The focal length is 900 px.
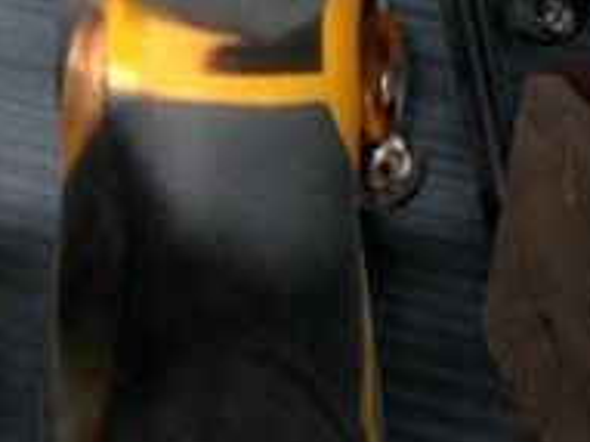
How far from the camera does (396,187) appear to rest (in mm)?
108

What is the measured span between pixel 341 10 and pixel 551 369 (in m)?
0.04

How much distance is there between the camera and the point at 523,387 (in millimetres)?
66

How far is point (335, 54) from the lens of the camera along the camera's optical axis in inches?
3.49

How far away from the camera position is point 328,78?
3.45 inches

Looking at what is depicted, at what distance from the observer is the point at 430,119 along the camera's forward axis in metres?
0.12

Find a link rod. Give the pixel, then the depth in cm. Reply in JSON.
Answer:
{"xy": [532, 7], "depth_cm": 11.2}

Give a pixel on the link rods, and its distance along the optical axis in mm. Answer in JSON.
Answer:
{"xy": [483, 81], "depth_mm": 109}

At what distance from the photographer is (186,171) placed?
0.268ft

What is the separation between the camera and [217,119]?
0.08 metres

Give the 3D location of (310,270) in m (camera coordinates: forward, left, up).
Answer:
(0.084, -0.001, -0.005)

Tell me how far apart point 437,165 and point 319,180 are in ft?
0.11

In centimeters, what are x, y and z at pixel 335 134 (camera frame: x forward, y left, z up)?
(8.9, -0.4, 0.8)

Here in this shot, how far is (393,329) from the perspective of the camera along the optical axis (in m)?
0.11
